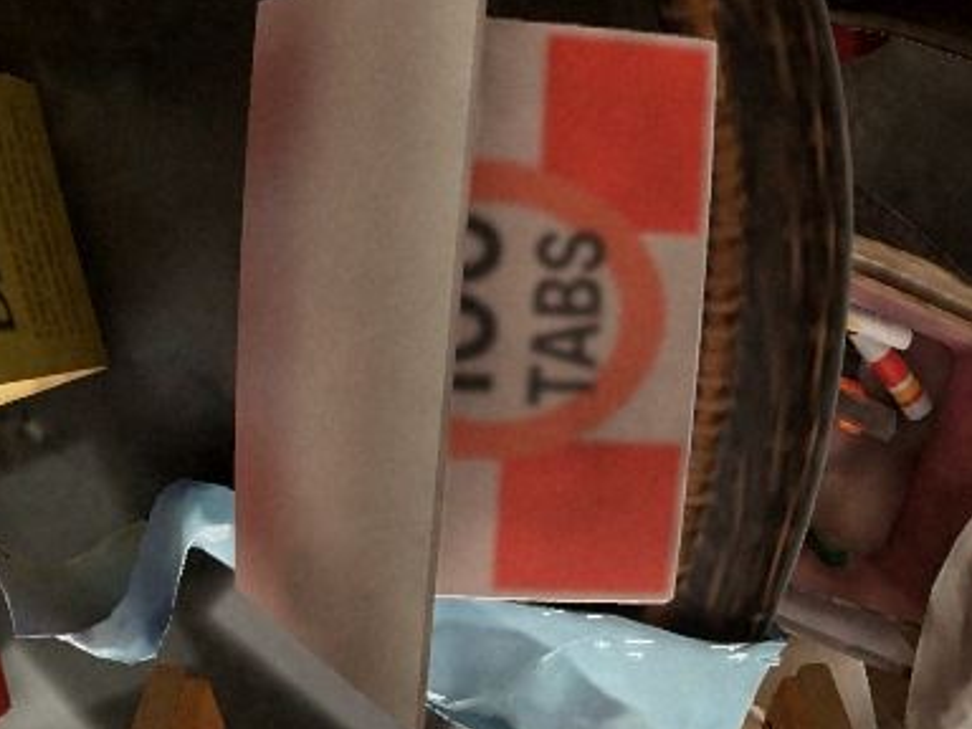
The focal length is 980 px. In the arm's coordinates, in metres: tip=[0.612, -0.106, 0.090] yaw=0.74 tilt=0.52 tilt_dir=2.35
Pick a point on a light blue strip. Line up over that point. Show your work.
Light blue strip: at (621, 689)
Where the gripper would land: (494, 481)
Gap right in the picture ≈ 0.038 m
Gap up in the picture ≈ -0.073 m
Picture right, in the arm's axes = (cos(yaw), sin(yaw)) = (cos(0.74), sin(0.74)) = (0.738, 0.674)
Picture up, in the arm's axes = (-sin(yaw), cos(yaw)) = (-0.674, 0.738)
Move = gap right * picture right + gap up * picture up = 0.038 * (0.738, 0.674) + (-0.073) * (-0.674, 0.738) = (0.077, -0.028) m
New position = tip + move = (0.612, -0.106) + (0.077, -0.028) = (0.689, -0.134) m
Length of the move = sqrt(0.077^2 + (-0.028)^2) = 0.082 m
Lined up before moving (within 0.02 m)? 0.082 >= 0.02, so no
